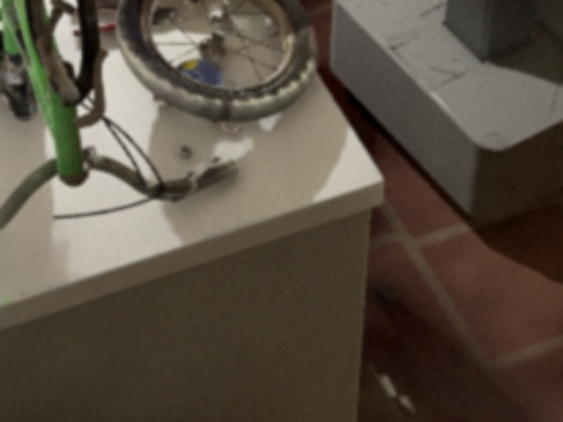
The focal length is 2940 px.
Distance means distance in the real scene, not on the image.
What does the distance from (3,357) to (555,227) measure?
152.2 centimetres

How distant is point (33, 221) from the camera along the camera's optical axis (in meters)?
4.043

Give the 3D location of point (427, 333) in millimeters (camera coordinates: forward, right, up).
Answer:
(5103, 253, -212)

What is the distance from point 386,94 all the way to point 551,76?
30.6 centimetres

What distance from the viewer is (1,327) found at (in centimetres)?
397.3

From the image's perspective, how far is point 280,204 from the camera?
407.3 cm

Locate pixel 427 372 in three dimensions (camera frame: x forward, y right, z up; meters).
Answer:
(5.047, 0.250, -0.277)

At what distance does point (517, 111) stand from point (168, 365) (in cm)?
114.0

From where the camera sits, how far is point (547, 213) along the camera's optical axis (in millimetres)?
5293

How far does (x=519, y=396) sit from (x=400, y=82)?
0.609 metres

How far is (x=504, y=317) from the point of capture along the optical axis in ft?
16.835

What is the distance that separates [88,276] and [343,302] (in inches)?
18.42

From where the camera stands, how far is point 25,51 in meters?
4.001

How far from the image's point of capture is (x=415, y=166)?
5.360m

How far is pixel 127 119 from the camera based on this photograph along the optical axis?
4.172 metres

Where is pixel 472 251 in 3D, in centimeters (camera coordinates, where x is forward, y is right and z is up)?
(522.8, 33.9, -7.2)

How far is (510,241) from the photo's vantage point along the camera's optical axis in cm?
524.6
